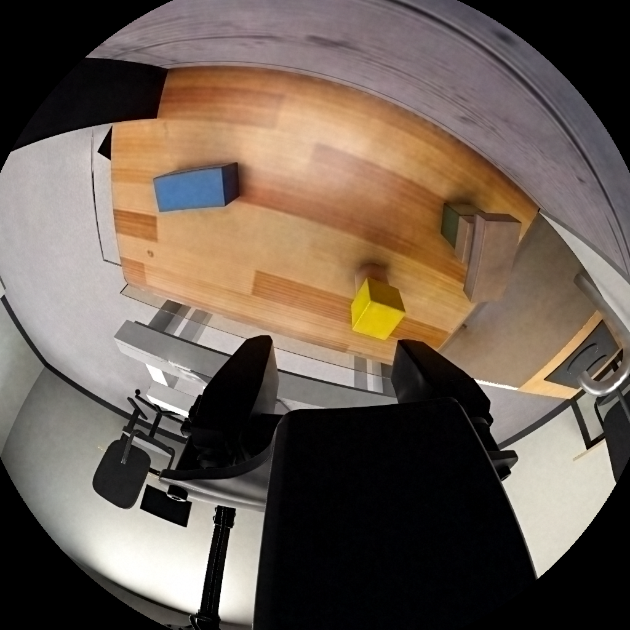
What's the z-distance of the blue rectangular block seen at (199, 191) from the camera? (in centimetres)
13.3
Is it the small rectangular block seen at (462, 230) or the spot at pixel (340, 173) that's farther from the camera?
spot at pixel (340, 173)
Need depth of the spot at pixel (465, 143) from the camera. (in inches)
4.5
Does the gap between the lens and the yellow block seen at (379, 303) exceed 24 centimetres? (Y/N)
N
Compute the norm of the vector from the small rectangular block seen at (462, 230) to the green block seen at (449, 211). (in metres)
0.026
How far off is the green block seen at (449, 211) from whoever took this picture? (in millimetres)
142
